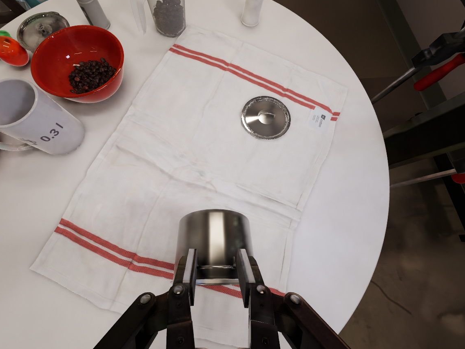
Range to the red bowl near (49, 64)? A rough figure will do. 0.33 metres
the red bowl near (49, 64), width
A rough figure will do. 0.16 metres
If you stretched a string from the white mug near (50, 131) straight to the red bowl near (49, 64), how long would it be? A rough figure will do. 0.16 metres
